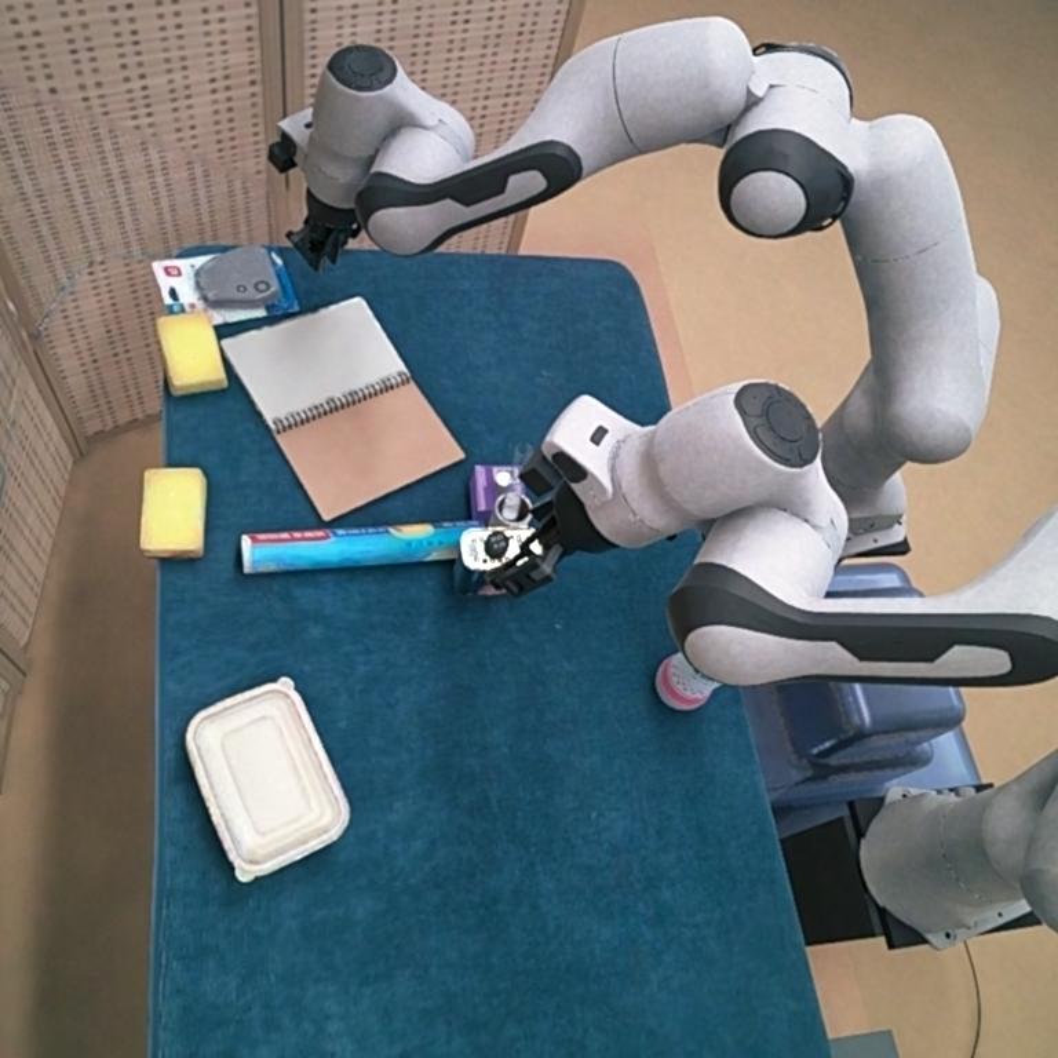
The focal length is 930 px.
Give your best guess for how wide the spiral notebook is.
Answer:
The real-world width of the spiral notebook is close to 8.3 inches.
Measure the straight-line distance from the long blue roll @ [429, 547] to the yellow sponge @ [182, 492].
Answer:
The actual distance between the long blue roll @ [429, 547] and the yellow sponge @ [182, 492] is close to 12.1 inches.
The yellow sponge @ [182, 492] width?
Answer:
To fit around the yellow sponge @ [182, 492], the fingers should spread 2.8 inches.
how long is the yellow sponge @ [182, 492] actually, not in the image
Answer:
A ruler laid along the yellow sponge @ [182, 492] would read about 4.5 inches.
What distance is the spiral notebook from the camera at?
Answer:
From the viewpoint of this photo, the spiral notebook is 50.7 inches away.
